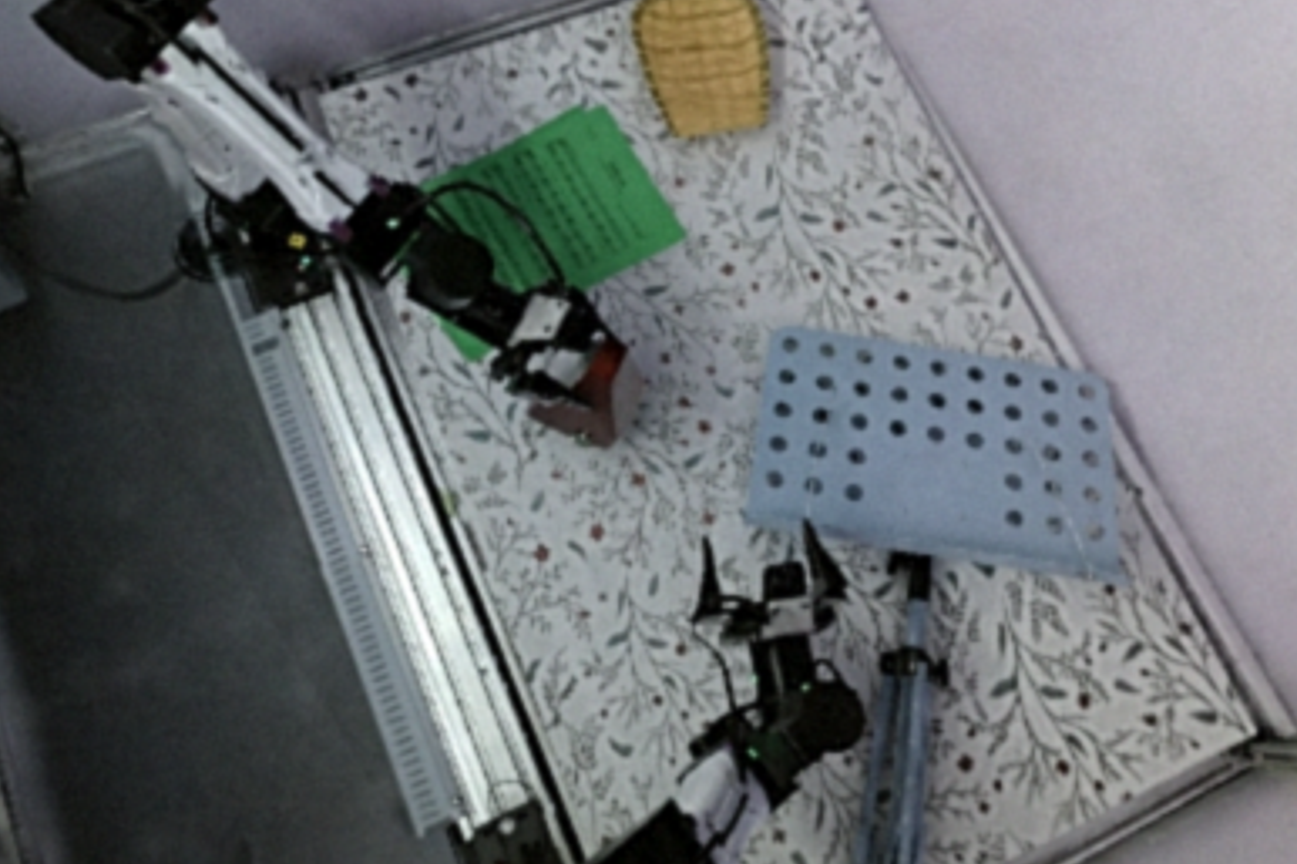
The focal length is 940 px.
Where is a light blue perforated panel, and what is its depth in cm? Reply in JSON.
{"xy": [969, 512], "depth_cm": 100.9}
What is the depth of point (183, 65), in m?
0.70
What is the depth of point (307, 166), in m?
0.77
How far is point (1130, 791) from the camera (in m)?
1.00
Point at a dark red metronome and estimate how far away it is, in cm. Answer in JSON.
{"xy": [599, 425], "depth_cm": 97.4}
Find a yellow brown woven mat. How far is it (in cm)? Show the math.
Location: (697, 85)
Endpoints: (642, 66), (768, 48)
Size in the image = √((768 - 642)² + (66 - 48)²) = 127 px
Real size ≈ 16.0 cm
Depth = focal length × real size / size in the image = 940 × 16.0 / 127 = 118.4 cm
